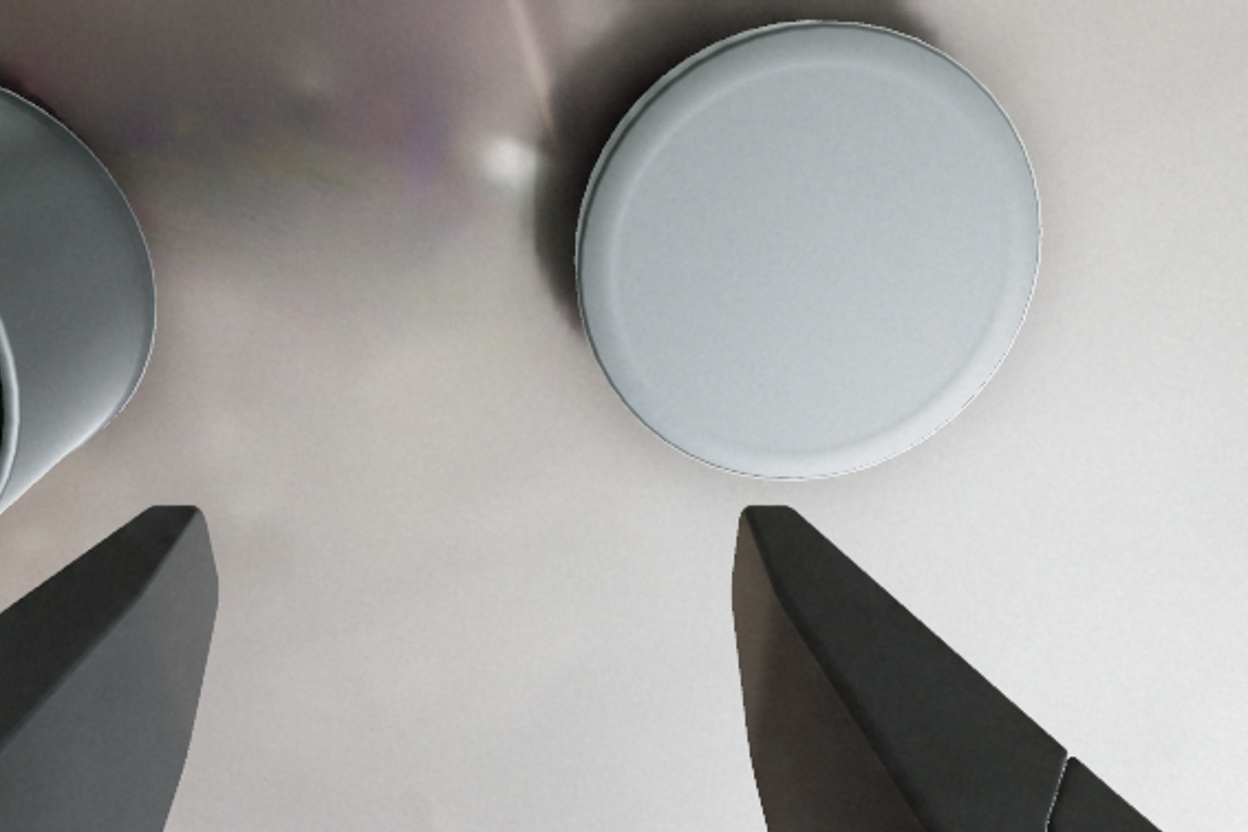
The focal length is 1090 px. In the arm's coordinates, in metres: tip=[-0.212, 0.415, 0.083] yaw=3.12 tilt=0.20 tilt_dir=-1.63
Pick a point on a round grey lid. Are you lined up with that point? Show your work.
Round grey lid: at (735, 281)
Going straight down, the gripper lands at: (498, 323)
Error right in the picture ≈ 0.034 m
Error up in the picture ≈ 0.009 m
Picture right, in the arm's axes = (cos(yaw), sin(yaw)) = (cos(3.12), sin(3.12)) = (-1.000, 0.022)
Picture up, in the arm's axes = (-sin(yaw), cos(yaw)) = (-0.022, -1.000)
Move = error right * picture right + error up * picture up = 0.034 * (-1.000, 0.022) + 0.009 * (-0.022, -1.000) = (-0.034, -0.008) m
Goal = tip + move = (-0.212, 0.415) + (-0.034, -0.008) = (-0.246, 0.407) m
Distance to move = sqrt((-0.034)^2 + (-0.008)^2) = 0.035 m
Lined up (within 0.02 m)? 0.035 >= 0.02, so no
